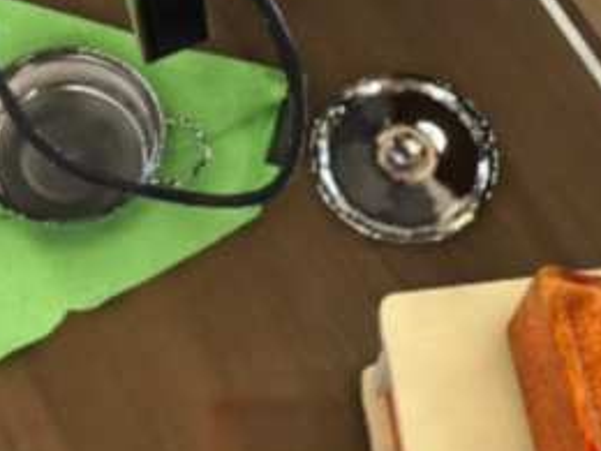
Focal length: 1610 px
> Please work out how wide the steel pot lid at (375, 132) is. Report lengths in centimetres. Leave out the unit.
9.8
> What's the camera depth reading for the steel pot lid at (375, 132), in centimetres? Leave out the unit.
85.2
